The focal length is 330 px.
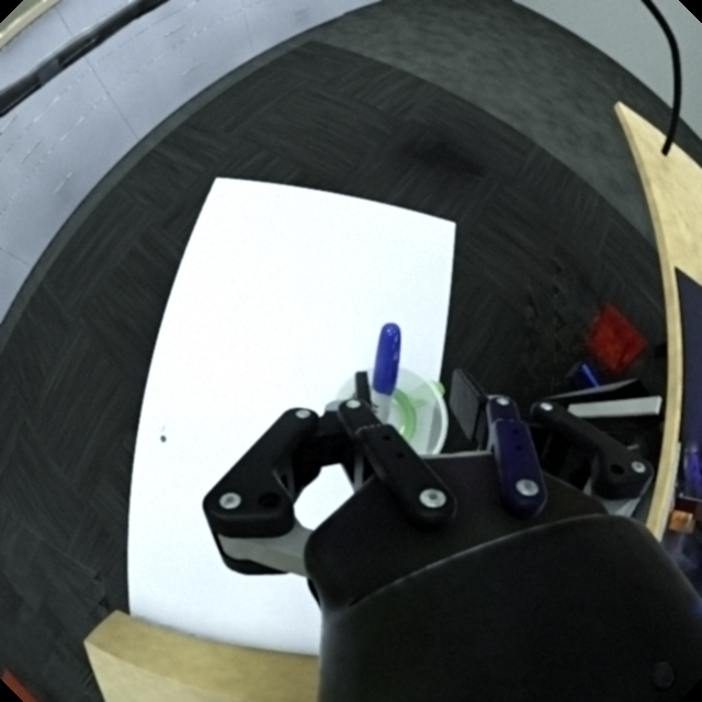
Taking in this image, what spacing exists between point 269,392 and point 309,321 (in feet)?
0.259

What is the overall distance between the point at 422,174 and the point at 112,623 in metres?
1.433

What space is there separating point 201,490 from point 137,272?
1.063 meters

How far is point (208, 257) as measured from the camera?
1.100 ft

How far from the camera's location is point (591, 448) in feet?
0.296

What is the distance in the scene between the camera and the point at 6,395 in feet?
3.002

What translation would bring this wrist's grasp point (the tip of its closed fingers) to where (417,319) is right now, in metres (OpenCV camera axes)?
(0.036, -0.049, 0.154)

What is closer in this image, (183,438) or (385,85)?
(183,438)

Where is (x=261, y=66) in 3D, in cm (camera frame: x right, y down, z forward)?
(-47.9, -152.5, 126.6)

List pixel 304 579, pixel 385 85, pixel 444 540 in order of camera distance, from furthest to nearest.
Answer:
pixel 385 85
pixel 304 579
pixel 444 540

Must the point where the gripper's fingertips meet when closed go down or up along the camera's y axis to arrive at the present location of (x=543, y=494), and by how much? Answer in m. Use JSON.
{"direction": "down", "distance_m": 0.017}

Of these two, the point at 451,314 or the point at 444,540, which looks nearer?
the point at 444,540

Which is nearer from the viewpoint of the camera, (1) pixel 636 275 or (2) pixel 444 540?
(2) pixel 444 540

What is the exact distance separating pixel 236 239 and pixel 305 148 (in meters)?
1.041

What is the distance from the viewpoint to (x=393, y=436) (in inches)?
3.72

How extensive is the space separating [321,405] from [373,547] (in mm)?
247

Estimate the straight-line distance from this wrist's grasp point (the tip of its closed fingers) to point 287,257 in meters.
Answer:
0.224

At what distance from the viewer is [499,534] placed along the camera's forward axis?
0.209ft

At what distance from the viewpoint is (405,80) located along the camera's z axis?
124.2cm

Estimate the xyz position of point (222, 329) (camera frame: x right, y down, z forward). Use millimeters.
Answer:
(-131, -22, 320)

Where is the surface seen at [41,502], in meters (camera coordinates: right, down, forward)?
(-1.288, 0.631, 0.837)

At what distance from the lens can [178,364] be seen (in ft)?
1.024

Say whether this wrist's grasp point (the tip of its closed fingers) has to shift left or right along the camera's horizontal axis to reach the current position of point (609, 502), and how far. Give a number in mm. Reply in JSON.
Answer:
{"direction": "right", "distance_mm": 49}

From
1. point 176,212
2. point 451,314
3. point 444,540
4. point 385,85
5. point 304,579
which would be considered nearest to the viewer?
point 444,540

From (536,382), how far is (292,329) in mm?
941

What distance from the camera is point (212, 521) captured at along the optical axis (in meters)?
0.069

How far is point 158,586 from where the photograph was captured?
0.263 m
